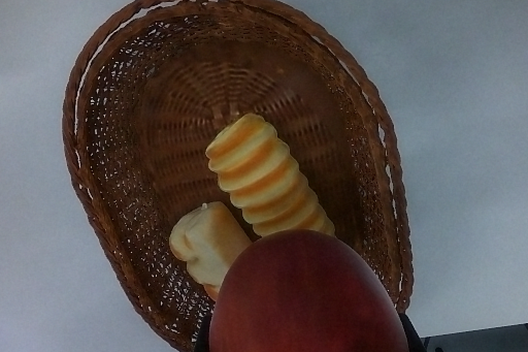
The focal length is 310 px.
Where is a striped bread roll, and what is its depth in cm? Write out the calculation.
Position in the image: (270, 194)
Endpoints: (236, 207), (299, 171)
Size in pixels = √((299 - 236)² + (207 - 171)²) = 73 px
Real size ≈ 5.9 cm
Depth = focal length · real size / size in pixels = 310 · 5.9 / 73 = 25.1 cm
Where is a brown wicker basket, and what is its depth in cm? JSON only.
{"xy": [166, 120], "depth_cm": 28.9}
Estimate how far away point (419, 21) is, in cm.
24.0
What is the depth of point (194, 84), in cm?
27.3
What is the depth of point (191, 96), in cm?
27.8
